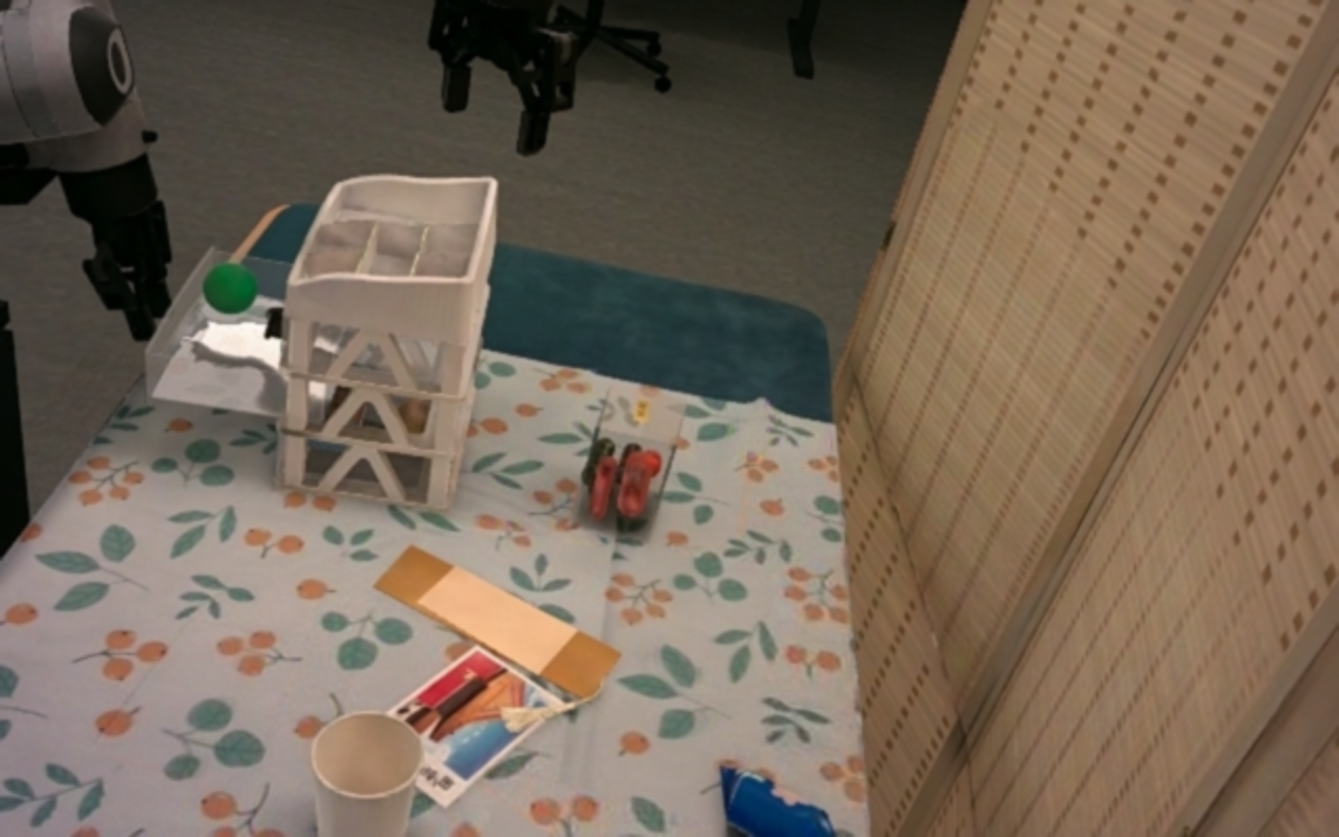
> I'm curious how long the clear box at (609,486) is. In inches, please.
5.6
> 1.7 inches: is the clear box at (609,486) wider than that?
yes
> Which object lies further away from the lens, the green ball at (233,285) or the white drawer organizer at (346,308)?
green ball
